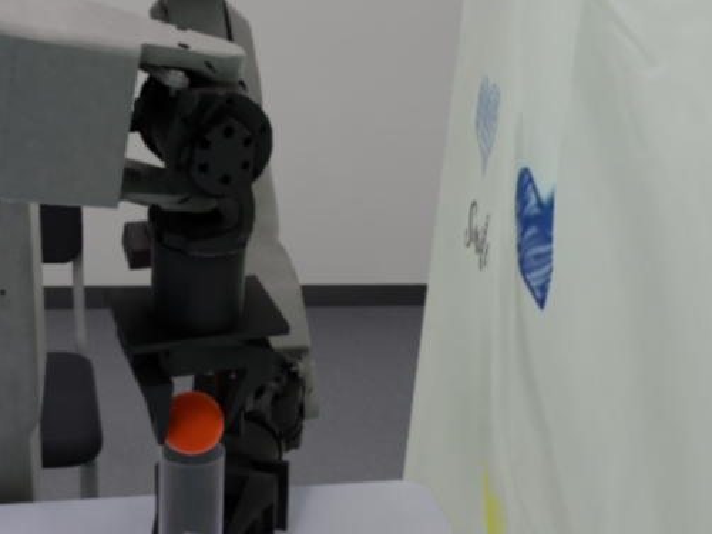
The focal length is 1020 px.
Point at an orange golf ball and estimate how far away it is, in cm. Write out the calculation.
Position in the image: (197, 415)
Edge pixels: (191, 453), (201, 393)
Apparent span = sqrt((201 - 191)^2 + (453 - 393)^2) = 61 px
Actual span ≈ 4.1 cm
Depth = focal length * actual span / apparent span = 1020 * 4.1 / 61 = 68.6 cm
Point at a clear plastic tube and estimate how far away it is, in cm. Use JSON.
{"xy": [190, 476], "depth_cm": 69.4}
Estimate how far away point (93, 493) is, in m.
1.642
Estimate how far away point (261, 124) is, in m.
0.558
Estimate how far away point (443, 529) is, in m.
0.907
